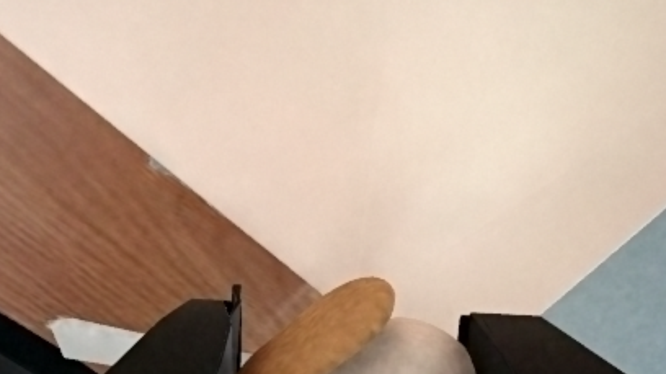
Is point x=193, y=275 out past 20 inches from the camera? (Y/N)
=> N.
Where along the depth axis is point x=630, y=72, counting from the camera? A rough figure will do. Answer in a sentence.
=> It's 4 inches away.
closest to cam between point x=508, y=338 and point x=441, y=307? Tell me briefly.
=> Should be point x=508, y=338.
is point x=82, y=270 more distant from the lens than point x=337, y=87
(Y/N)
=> Y.
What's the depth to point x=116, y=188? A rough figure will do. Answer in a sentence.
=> That's 8 inches.
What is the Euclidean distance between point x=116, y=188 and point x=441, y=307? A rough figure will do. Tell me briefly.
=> roughly 6 inches
